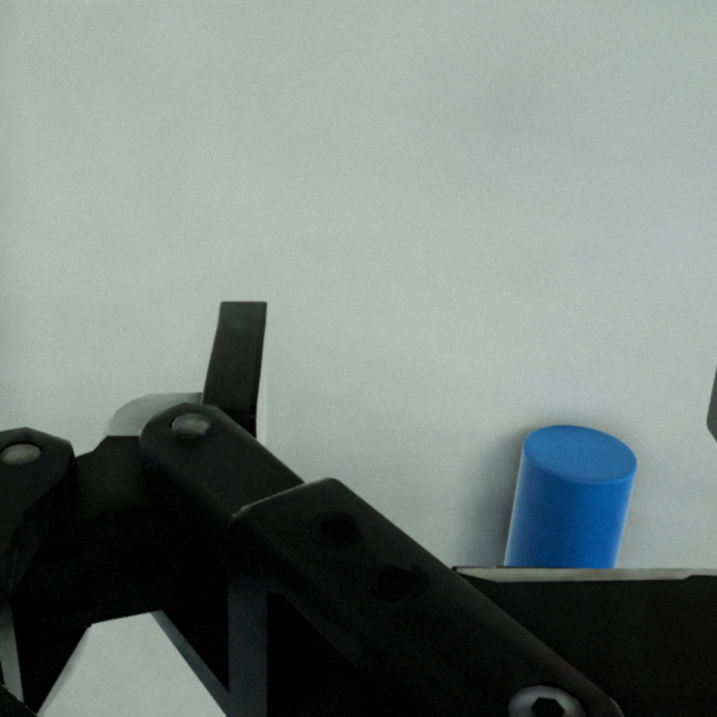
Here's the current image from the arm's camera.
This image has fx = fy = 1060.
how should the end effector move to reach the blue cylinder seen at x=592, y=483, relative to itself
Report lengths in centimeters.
4.4 centimetres to the right, 7.0 centimetres down, 6.6 centimetres forward
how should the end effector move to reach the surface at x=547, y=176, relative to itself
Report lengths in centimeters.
3.2 centimetres to the right, 0.0 centimetres up, 9.6 centimetres forward
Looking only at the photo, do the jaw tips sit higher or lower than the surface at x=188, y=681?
higher
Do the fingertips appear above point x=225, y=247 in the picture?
no
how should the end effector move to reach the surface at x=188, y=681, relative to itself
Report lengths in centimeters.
6.4 centimetres to the left, 16.1 centimetres down, 9.6 centimetres forward
